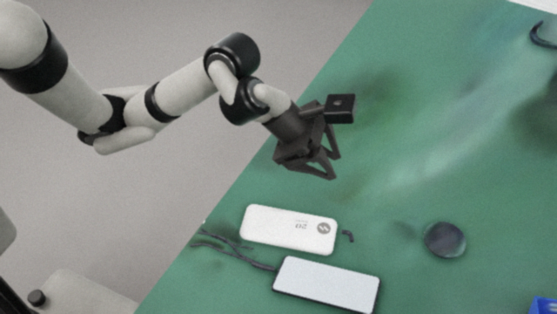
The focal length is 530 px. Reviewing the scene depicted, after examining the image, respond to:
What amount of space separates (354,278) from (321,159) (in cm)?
21.9

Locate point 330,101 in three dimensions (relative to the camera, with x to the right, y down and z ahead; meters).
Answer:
(0.073, -0.078, 0.741)

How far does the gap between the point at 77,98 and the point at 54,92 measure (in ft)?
0.156

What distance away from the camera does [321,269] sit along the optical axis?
866 mm

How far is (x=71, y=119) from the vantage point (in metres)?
0.798

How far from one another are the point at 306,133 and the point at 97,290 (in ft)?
3.160

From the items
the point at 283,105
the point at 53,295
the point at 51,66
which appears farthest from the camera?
the point at 53,295

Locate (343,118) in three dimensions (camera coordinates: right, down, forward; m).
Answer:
(0.089, -0.053, 0.726)

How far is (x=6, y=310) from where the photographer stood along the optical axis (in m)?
1.104

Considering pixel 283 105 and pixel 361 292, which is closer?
pixel 283 105

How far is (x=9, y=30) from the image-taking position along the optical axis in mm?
611

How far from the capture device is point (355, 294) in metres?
0.838

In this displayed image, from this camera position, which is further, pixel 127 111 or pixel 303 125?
pixel 127 111

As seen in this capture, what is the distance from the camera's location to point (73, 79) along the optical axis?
0.743 metres

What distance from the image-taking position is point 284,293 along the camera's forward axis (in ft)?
2.765

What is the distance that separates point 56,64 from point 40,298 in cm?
94.4

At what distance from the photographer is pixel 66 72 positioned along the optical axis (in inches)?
28.43

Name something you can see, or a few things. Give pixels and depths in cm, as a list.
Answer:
- dark grey cable (258, 266): 87.0 cm
- phone (359, 288): 84.5 cm
- dark round cap (440, 240): 89.9 cm
- white power bank (267, 220): 91.8 cm
